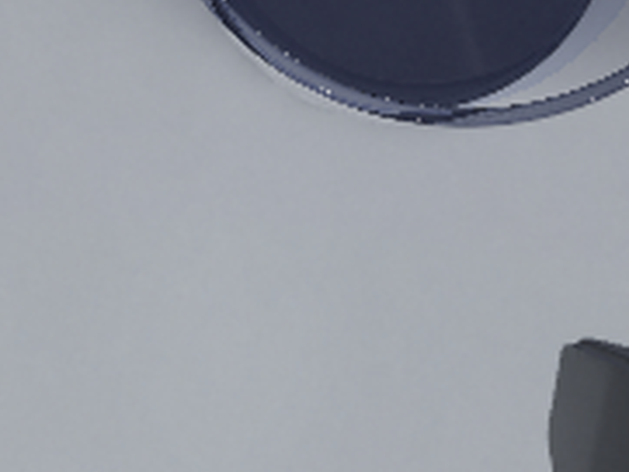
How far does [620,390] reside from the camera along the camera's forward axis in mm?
110

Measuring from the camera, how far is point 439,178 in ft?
0.91

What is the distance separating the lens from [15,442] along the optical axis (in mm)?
277

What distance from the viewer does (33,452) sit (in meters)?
0.28

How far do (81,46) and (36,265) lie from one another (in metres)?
0.04

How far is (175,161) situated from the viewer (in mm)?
275

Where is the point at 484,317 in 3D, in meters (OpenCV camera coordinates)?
(0.029, 0.014, 0.277)

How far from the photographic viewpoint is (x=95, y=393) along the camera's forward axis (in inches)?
10.90

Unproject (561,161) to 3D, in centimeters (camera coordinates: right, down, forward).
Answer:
(4.1, -1.3, 27.6)

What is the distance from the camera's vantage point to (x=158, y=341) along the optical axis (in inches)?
10.89

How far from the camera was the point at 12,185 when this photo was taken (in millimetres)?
275

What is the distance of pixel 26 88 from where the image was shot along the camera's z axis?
27.4cm

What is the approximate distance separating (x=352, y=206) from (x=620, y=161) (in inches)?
1.79

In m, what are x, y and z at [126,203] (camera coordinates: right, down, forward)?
(-0.032, -0.006, 0.275)
